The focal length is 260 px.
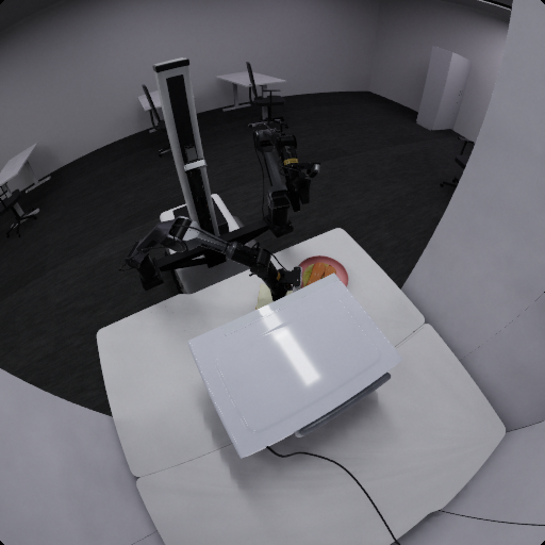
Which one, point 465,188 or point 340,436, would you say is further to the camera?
point 340,436

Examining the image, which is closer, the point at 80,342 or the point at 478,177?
the point at 478,177

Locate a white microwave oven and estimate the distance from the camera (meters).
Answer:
(258,402), 0.523 meters

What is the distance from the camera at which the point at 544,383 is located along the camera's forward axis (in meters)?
0.442

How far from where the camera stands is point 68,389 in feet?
4.526

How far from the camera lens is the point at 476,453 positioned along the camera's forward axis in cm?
56.5

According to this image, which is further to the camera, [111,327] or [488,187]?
[111,327]

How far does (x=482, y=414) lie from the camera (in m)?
0.650

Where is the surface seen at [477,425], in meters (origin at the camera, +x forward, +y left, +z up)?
(0.630, -0.737, -0.550)

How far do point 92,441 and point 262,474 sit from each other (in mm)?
501

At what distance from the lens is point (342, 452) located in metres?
0.645

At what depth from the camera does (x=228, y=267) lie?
1505 mm

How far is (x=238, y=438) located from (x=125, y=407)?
51.0 cm

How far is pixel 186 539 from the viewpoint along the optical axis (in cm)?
46.2

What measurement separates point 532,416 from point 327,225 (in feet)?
6.899

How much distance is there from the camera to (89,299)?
1.856 m

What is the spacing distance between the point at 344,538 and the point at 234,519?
32.8cm

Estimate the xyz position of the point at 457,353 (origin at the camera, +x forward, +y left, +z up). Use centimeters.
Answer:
(80.6, -71.0, -31.3)
